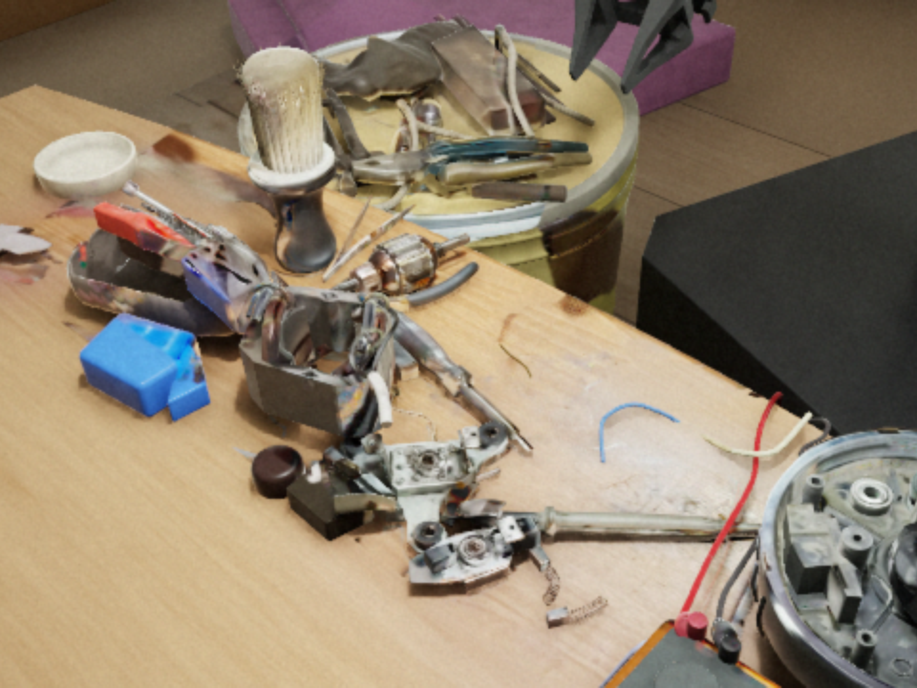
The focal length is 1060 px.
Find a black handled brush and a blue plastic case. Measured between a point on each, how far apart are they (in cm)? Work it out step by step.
Black handled brush: pixel (287, 104), depth ≈ 63.4 cm
Blue plastic case: pixel (161, 356), depth ≈ 61.7 cm
Offset across the image ≈ 16.5 cm
Depth offset = 63.4 - 61.7 = 1.7 cm
Distance = sqrt(offset across the image^2 + depth offset^2) = sqrt(16.5^2 + 1.7^2) = 16.6 cm
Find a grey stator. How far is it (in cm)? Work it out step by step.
Location: (352, 396)
Opposite edges: (240, 341), (395, 371)
Span in the image = sqrt((395 - 240)^2 + (371 - 341)^2) = 158 px
Actual span ≈ 8.7 cm
Distance = focal length * actual span / span in the image = 1060 * 8.7 / 158 = 58.4 cm
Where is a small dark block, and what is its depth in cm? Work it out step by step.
Location: (323, 501)
Opposite edges: (319, 533), (372, 475)
Span in the image = sqrt((372 - 319)^2 + (533 - 475)^2) = 79 px
Actual span ≈ 3.9 cm
Distance = focal length * actual span / span in the image = 1060 * 3.9 / 79 = 52.3 cm
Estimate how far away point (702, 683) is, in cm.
41.0
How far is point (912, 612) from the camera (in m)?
0.435
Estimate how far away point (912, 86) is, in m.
2.065
